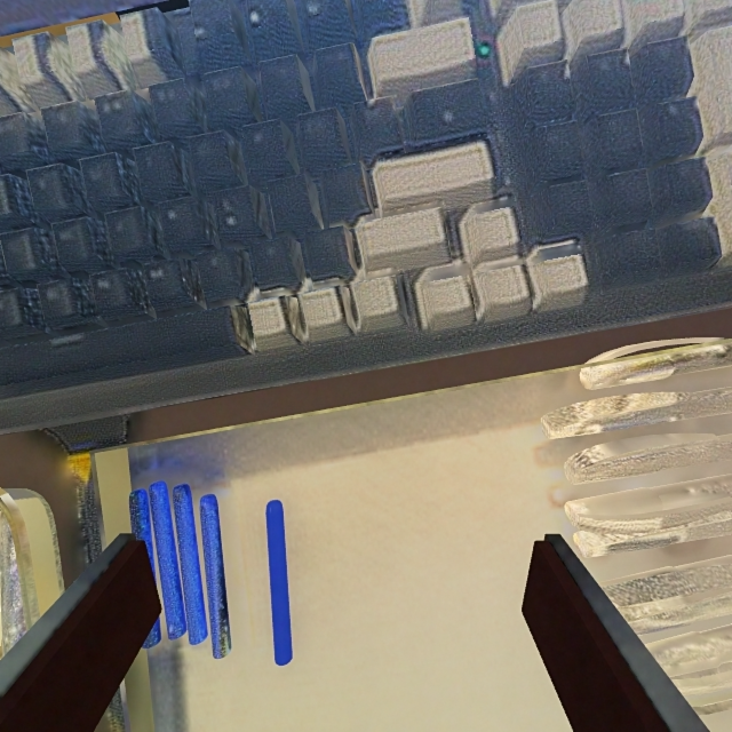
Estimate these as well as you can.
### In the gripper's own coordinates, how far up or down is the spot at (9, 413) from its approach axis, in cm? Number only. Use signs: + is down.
-1.8

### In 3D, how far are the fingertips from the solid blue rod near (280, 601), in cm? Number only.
5.7

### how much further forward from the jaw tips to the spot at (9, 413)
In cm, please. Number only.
5.4

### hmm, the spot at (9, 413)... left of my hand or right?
left

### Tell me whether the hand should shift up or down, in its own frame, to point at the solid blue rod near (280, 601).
down

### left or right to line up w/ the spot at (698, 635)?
right

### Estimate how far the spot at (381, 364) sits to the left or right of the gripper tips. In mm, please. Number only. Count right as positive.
+12

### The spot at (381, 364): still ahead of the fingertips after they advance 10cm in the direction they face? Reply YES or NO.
NO

